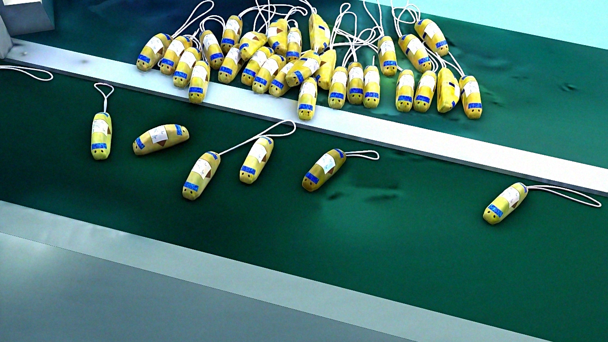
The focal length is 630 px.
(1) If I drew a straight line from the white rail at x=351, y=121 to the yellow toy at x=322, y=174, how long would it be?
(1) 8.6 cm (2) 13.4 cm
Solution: 2
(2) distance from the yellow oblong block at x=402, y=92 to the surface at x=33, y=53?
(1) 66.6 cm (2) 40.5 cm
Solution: 1
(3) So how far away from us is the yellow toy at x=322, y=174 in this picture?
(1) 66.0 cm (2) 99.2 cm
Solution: 2
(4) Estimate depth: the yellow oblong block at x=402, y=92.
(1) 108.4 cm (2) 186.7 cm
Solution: 1
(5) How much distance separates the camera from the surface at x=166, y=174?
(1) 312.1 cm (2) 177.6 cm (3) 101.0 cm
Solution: 3
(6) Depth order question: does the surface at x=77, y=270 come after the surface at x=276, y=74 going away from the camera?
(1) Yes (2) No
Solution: 2
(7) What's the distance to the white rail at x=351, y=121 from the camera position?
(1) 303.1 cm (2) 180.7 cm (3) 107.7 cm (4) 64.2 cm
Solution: 3
